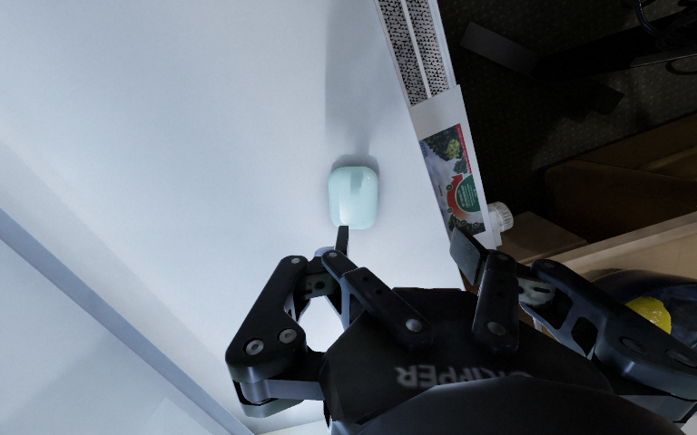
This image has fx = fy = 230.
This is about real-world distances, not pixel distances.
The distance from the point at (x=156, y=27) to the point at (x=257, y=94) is 3.3 inches.
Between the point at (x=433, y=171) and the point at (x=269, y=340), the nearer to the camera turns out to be the point at (x=269, y=340).
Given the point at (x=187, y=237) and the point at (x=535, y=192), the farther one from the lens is the point at (x=535, y=192).
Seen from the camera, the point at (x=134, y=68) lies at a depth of 7.3 inches.
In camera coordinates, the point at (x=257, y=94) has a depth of 7.5 inches.
